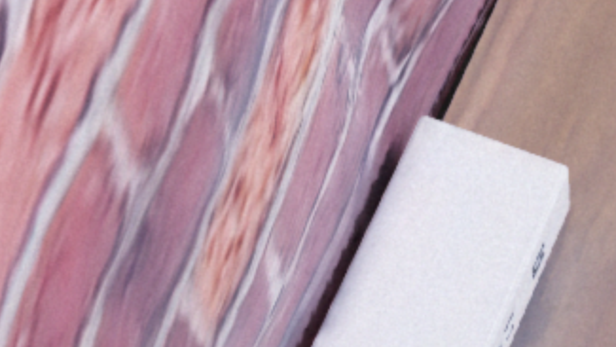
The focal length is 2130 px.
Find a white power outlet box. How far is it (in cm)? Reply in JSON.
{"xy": [421, 272], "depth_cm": 91.6}
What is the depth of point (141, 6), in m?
0.572
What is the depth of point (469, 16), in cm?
102.4
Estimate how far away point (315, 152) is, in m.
0.827
